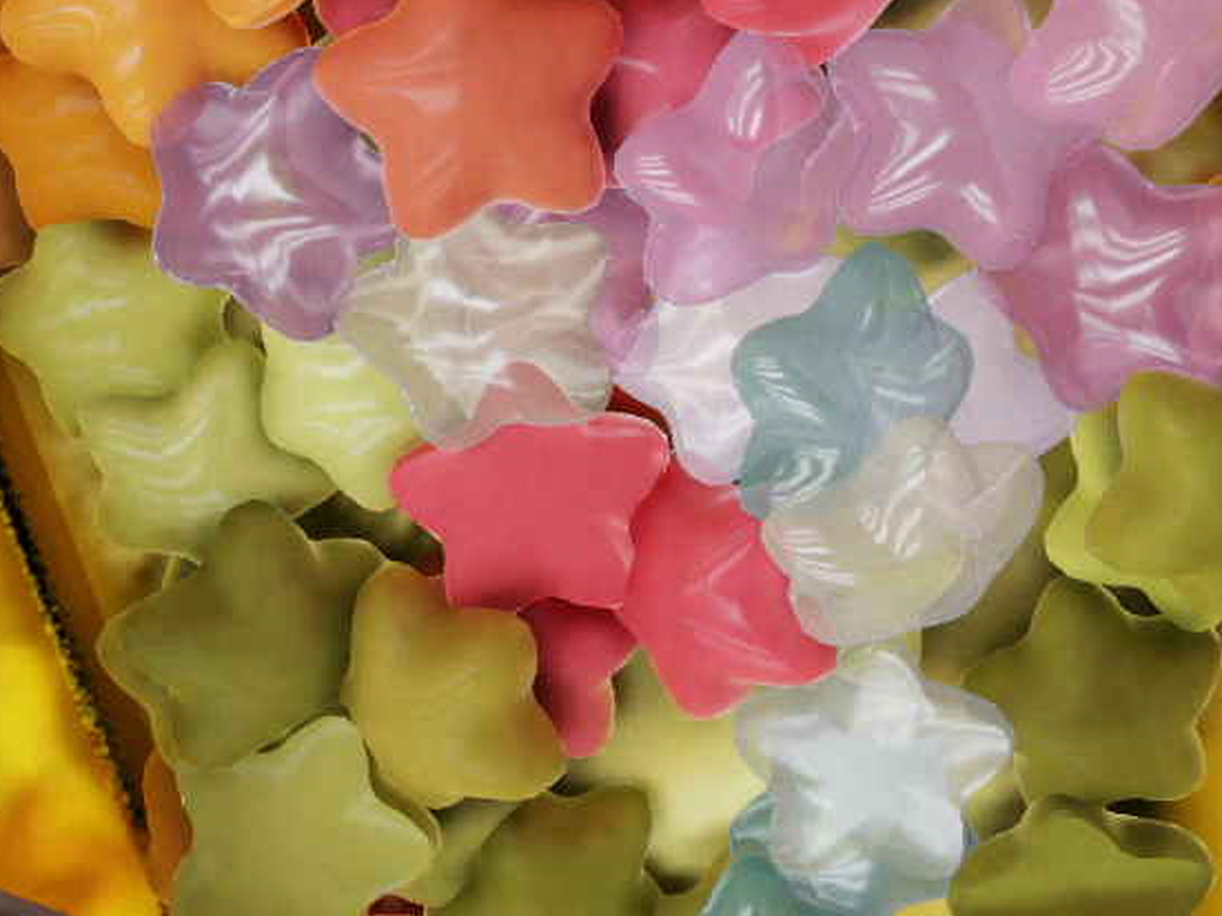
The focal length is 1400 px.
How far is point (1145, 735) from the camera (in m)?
0.104
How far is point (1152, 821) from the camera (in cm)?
11.0
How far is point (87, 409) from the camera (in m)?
0.103
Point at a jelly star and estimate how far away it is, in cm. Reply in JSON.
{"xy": [928, 752], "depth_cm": 10.2}
